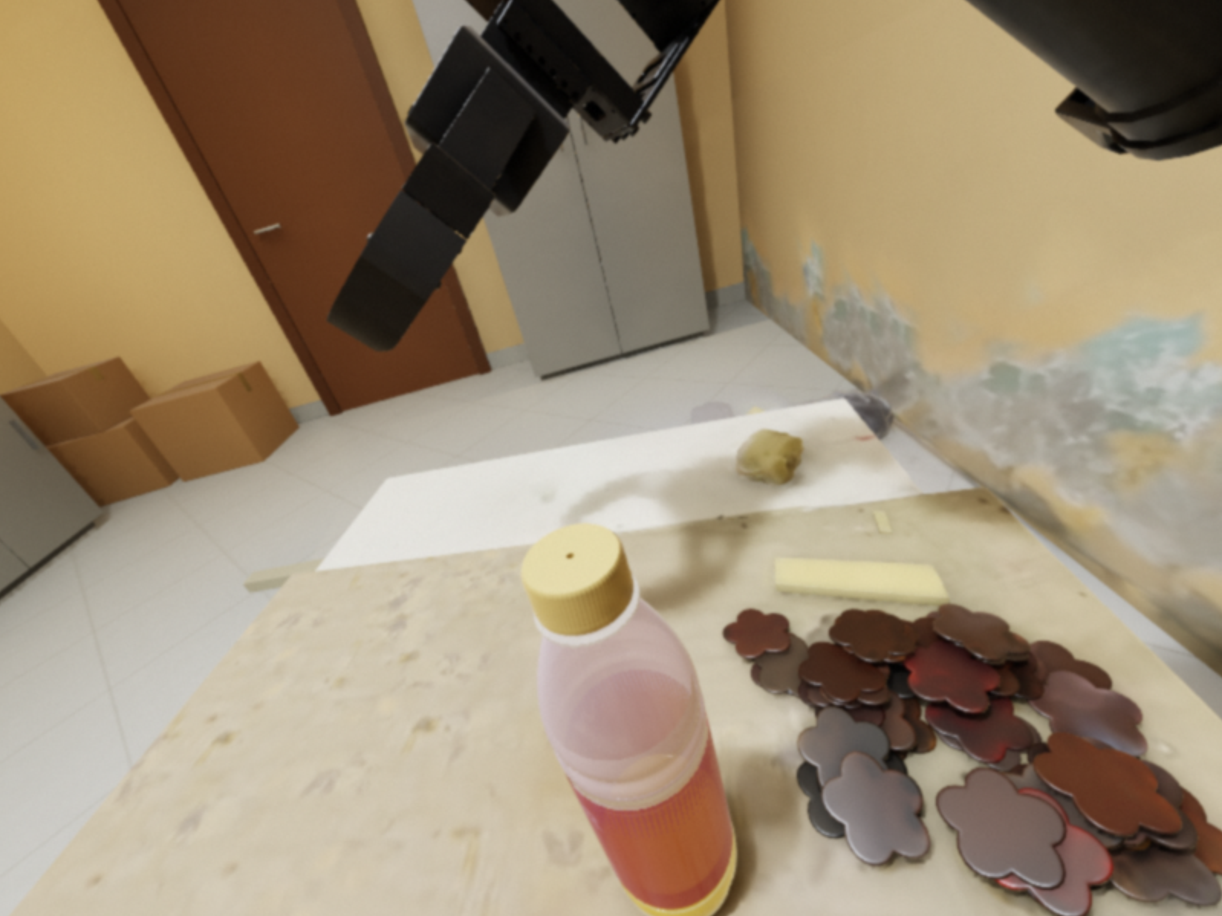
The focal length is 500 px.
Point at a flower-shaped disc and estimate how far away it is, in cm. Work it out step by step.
Location: (815, 740)
Endpoints: (799, 753), (883, 731)
Apparent size = sqrt((883 - 799)^2 + (753 - 731)^2) = 87 px
Actual size: about 4.1 cm
Depth = focal length * actual size / apparent size = 500 * 4.1 / 87 = 23.6 cm
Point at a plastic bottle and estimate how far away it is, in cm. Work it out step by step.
Location: (656, 831)
Endpoints: (572, 786), (710, 730)
Apparent size = sqrt((710 - 572)^2 + (786 - 730)^2) = 149 px
Actual size: about 5.1 cm
Depth = focal length * actual size / apparent size = 500 * 5.1 / 149 = 17.1 cm
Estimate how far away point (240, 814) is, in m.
0.299
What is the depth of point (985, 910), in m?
0.190
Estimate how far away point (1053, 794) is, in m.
0.204
